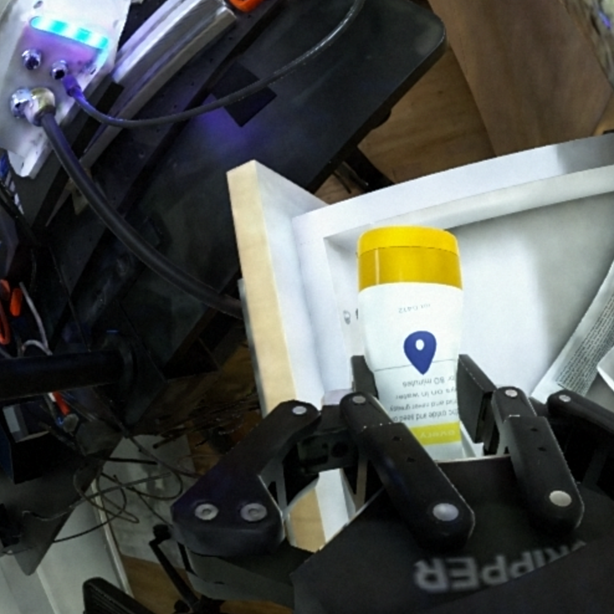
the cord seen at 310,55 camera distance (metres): 0.232
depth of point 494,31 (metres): 0.360
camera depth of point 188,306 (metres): 0.310
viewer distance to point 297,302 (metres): 0.205
